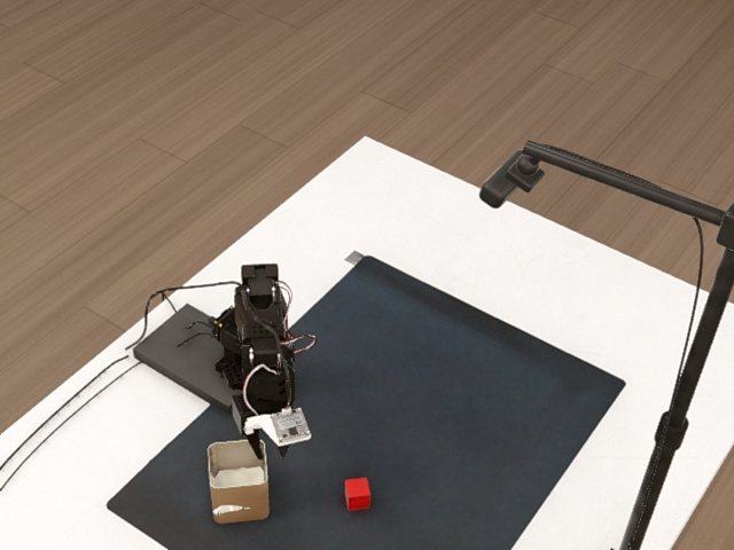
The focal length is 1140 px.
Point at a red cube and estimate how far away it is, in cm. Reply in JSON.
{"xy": [354, 501], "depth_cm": 154.8}
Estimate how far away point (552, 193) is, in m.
3.250
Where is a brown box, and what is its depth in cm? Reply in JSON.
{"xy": [256, 503], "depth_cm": 151.8}
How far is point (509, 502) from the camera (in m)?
1.580
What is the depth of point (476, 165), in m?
3.329
